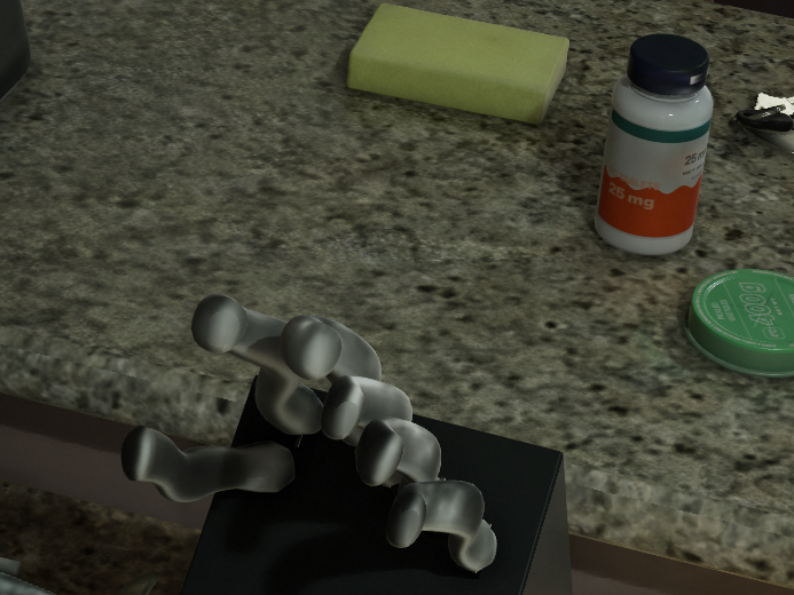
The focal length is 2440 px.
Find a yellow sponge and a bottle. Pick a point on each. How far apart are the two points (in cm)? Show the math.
Yellow sponge: pixel (390, 42), depth ~ 136.4 cm
Bottle: pixel (643, 121), depth ~ 119.9 cm
Difference in the image plane ~ 14.0 cm
Depth difference = 136.4 - 119.9 = 16.5 cm
Total distance = sqrt(difference in the image plane**2 + depth difference**2) = sqrt(14.0**2 + 16.5**2) = 21.6 cm
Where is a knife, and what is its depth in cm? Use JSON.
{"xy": [215, 332], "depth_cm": 83.0}
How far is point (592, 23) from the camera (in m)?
1.453
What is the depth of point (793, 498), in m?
1.087
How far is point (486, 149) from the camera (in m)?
1.319
